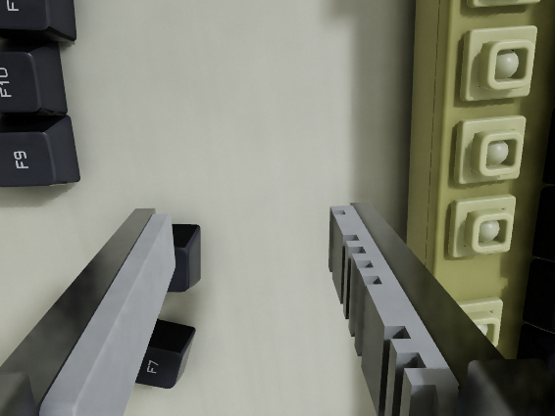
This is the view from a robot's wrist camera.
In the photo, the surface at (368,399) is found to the right of the gripper.
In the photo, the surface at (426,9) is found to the right of the gripper.
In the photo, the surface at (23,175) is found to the left of the gripper.
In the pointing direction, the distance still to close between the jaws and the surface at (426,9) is 3.3 cm.
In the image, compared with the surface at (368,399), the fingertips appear higher.
